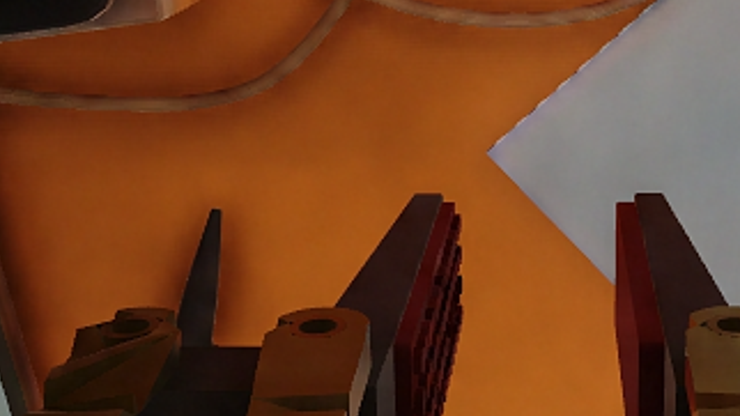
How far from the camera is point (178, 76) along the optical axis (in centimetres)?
26.6

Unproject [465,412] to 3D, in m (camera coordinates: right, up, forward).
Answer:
(0.024, -0.051, 0.288)

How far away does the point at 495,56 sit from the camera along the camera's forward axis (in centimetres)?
26.3

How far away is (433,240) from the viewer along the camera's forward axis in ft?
0.546

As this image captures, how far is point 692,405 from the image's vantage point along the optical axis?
0.348ft

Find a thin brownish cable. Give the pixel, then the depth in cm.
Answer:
(472, 14), 25.4 cm

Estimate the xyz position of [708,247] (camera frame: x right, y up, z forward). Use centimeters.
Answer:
(8.2, -1.0, 27.3)

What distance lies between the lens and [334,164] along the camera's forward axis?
0.271 m

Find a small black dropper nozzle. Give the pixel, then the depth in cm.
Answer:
(203, 270), 27.1 cm

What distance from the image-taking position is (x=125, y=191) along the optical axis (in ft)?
0.900

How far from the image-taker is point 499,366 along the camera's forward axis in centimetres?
28.4

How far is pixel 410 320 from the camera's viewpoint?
139 millimetres
